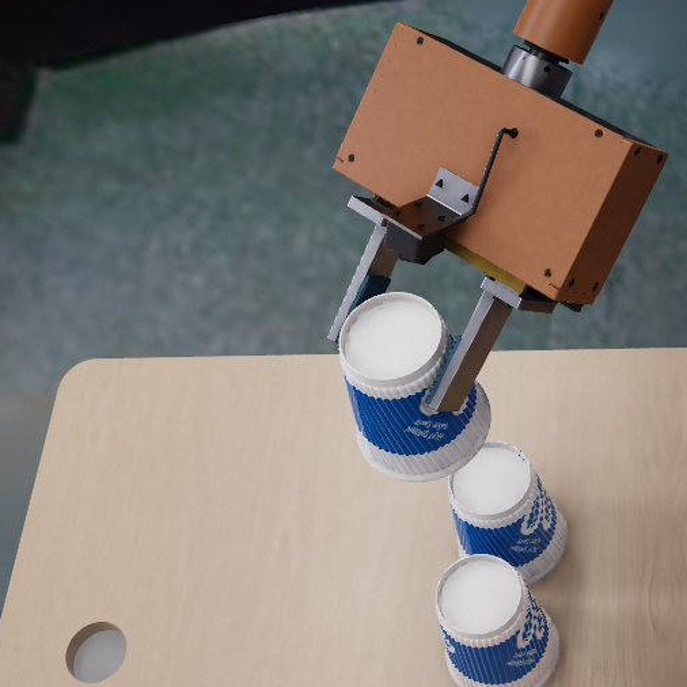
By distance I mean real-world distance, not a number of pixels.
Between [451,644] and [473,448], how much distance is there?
0.668ft

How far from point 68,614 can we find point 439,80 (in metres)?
0.57

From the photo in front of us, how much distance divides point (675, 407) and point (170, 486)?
387 millimetres

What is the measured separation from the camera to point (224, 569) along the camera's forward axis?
124.8 cm

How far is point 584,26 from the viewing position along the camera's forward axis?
852 mm

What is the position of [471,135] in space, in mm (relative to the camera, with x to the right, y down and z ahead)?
(66, -108, 871)

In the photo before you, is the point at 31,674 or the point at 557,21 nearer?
the point at 557,21

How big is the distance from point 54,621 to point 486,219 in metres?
0.56

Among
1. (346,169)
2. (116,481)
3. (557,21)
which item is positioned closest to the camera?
(557,21)

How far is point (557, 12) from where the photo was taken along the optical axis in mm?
849

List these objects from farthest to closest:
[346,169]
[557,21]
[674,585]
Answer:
1. [674,585]
2. [346,169]
3. [557,21]

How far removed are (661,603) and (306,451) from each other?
0.971ft

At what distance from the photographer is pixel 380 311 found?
91.7 centimetres

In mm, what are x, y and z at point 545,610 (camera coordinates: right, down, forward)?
(139, 184, 1167)

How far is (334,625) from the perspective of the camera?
3.940 feet

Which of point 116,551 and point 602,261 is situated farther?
point 116,551

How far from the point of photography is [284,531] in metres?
1.25

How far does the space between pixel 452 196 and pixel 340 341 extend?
0.328 feet

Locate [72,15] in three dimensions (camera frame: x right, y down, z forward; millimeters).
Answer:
(-389, -471, 2418)

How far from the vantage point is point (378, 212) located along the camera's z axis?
906 mm

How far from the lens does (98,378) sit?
4.507 feet

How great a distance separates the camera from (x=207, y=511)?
1.28m

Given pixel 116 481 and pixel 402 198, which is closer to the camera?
pixel 402 198
